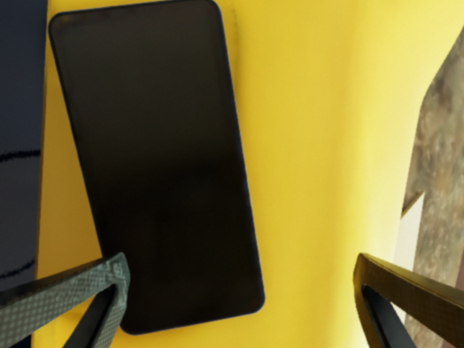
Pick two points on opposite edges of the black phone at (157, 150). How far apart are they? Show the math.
Physical span ≈ 15.8 cm
Endpoints: (131, 3), (189, 325)
Span in the image = √((189 - 131)² + (325 - 3)²) = 327 px
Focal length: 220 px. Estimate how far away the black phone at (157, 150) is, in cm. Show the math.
Distance = focal length × physical span / span in the image = 220 × 15.8 / 327 = 10.6 cm
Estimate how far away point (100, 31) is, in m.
0.10
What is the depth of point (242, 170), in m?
0.11
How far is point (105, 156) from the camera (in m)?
0.11
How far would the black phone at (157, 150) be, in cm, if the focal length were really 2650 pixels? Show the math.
Distance = focal length × physical span / span in the image = 2650 × 15.8 / 327 = 128.0 cm
